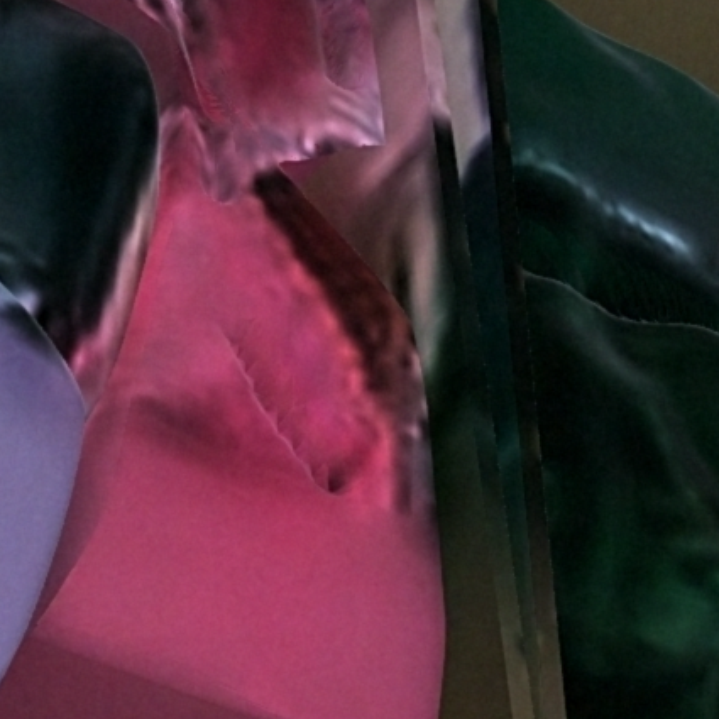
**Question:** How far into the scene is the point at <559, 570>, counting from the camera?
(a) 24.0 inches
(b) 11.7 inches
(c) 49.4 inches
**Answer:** a

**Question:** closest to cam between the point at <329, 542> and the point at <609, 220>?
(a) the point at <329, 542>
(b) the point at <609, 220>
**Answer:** a

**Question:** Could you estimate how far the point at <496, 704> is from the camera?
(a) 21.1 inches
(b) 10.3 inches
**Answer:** a

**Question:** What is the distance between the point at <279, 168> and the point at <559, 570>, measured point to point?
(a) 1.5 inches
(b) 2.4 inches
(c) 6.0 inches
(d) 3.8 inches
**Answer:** d

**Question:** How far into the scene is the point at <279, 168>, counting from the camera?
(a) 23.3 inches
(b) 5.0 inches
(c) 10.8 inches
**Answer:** a

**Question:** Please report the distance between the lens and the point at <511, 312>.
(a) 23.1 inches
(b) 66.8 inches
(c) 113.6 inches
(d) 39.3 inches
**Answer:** a

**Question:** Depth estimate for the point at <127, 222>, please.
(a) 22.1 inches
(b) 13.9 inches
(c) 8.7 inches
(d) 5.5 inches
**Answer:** a

